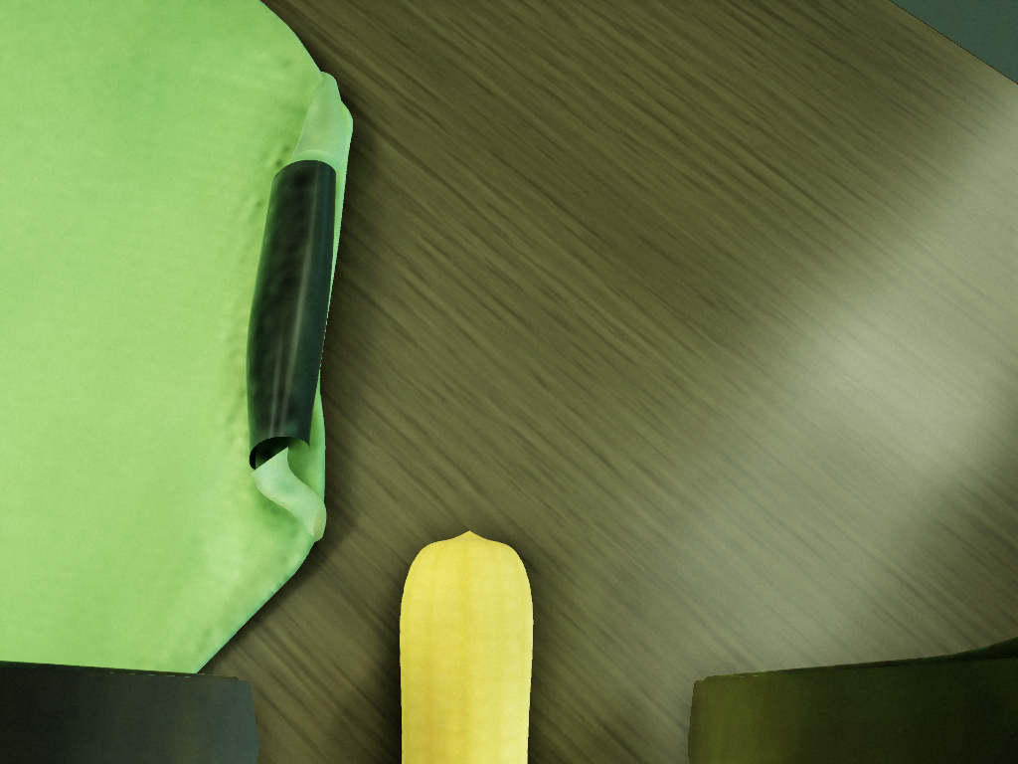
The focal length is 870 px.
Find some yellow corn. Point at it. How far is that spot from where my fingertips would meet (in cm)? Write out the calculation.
Where the fingertips would meet: at (472, 712), depth ≈ 10.9 cm
Yellow corn: at (442, 644), depth ≈ 11.0 cm
Ahead = object depth - fingertip depth = 11.0 - 10.9 = 0.1 cm
Right of the fingertips ≈ -0.4 cm
Down from the fingertips ≈ -0.8 cm
Total distance = √(ahead² + right² + down²) = √(0.1² + (-0.4)² + (-0.8)²) = 0.9 cm
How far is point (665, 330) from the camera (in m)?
0.142
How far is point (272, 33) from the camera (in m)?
0.155
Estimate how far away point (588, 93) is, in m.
0.156
